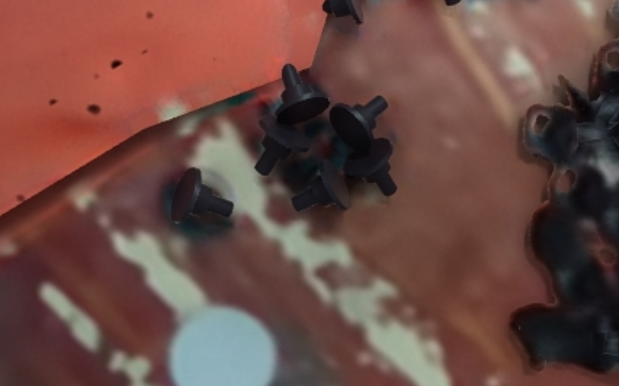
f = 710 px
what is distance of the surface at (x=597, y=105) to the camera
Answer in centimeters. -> Around 18.5 cm
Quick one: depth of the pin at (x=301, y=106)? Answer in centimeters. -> Around 17.4 cm
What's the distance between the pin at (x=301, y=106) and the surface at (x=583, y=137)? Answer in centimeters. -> Around 7.4 cm
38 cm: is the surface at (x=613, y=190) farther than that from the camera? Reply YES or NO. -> NO
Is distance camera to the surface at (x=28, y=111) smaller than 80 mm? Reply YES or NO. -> NO
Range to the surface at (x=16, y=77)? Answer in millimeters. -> Around 160 mm
